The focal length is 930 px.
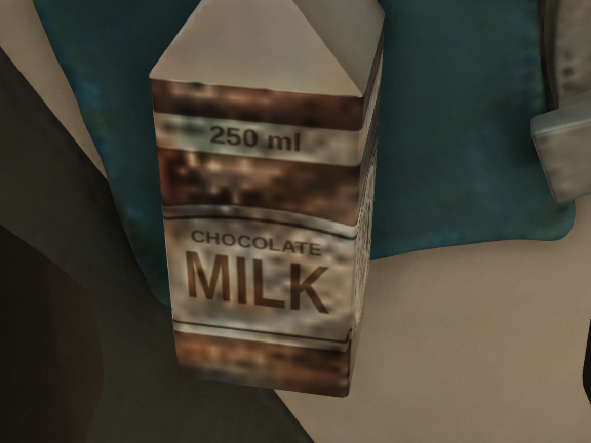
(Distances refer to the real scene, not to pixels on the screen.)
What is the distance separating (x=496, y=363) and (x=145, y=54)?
0.393 ft

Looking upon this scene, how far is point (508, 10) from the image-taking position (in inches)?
7.07

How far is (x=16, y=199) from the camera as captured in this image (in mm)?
207

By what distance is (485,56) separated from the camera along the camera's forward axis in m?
0.186

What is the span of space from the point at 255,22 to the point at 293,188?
3.2 centimetres

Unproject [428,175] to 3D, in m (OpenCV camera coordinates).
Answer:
(0.030, -0.010, 0.207)

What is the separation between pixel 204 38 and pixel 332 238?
0.146 ft

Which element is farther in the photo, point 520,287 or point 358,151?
point 520,287

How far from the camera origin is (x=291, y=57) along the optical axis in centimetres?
15.6

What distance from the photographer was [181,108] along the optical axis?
16.5cm

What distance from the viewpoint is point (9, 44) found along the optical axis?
216 millimetres

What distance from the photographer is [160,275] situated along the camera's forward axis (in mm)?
238

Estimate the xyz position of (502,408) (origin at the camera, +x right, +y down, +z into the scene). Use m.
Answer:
(0.056, 0.051, 0.253)

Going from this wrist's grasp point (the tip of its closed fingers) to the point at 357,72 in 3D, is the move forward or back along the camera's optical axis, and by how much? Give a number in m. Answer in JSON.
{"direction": "forward", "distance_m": 0.057}

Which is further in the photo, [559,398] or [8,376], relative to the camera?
[559,398]

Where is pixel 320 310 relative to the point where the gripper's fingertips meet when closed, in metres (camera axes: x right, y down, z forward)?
(0.000, 0.005, 0.083)

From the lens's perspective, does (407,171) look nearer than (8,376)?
No

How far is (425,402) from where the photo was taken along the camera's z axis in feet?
0.842

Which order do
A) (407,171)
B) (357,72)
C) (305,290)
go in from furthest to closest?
(407,171) > (305,290) > (357,72)

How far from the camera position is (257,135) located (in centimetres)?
16.5

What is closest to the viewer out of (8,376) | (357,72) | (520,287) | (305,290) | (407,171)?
(8,376)

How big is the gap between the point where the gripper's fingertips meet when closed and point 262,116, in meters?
0.069

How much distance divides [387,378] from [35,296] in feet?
0.601

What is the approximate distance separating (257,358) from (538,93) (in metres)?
0.080

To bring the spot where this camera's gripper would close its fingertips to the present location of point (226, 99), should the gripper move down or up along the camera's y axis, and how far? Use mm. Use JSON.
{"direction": "up", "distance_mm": 34}

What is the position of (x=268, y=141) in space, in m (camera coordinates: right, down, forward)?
(-0.005, -0.014, 0.165)

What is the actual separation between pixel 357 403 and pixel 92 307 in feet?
0.562
